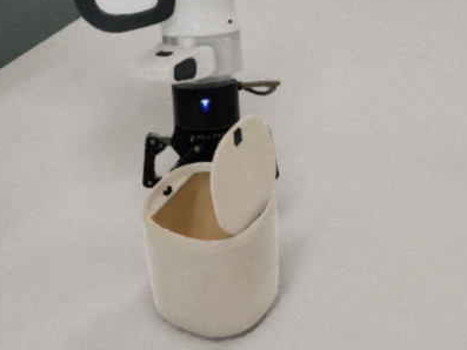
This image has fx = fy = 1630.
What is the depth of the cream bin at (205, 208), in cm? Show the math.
Real size ≈ 14.2 cm
Edge pixels: (142, 228), (277, 225)
Size in the image = √((277 - 142)² + (228 - 225)²) = 135 px
Depth = focal length · real size / size in the image = 1630 · 14.2 / 135 = 171.5 cm
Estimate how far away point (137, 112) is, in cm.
209.5
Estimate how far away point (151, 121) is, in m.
2.08
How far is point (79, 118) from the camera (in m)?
2.09
